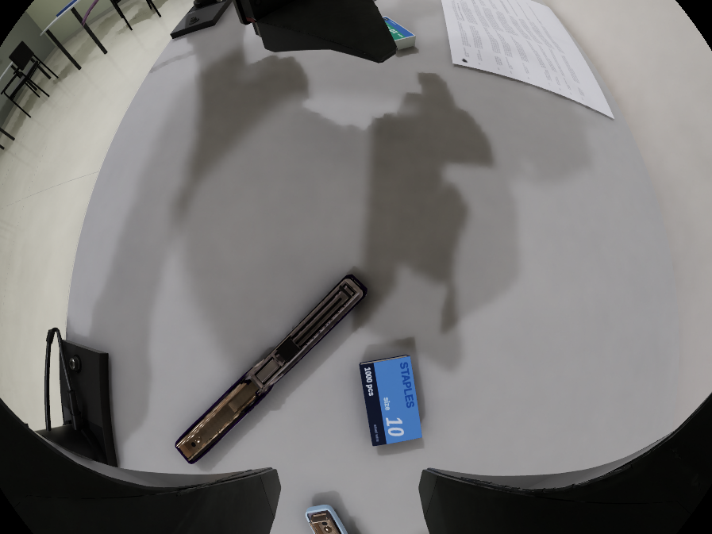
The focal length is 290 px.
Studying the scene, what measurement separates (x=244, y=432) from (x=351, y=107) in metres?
0.25

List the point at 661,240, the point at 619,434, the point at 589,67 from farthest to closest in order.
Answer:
the point at 589,67, the point at 661,240, the point at 619,434

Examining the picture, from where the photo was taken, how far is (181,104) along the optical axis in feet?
0.73

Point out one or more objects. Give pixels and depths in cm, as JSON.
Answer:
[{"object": "white printed paper", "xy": [514, 50], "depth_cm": 22.8}, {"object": "blue staple box", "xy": [381, 393], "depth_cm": 14.7}, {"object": "purple stapler", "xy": [248, 385], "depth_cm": 15.6}]

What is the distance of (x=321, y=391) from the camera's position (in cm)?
16.1

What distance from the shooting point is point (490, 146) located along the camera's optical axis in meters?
0.20

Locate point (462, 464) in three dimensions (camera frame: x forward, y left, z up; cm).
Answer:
(14.6, -6.9, -12.7)

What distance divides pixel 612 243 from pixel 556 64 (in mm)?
231

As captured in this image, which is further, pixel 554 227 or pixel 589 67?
pixel 589 67

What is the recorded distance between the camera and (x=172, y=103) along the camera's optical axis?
0.738 feet

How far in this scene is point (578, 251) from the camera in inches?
6.92

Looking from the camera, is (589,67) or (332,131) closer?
(332,131)

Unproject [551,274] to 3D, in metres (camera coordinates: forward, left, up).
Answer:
(0.172, -0.139, -0.006)

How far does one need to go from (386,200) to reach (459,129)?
91mm

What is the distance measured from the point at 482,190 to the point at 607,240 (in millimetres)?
126

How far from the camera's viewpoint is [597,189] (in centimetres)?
18.8

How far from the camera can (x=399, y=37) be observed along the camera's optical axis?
0.707 ft

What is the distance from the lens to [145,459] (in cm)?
14.8
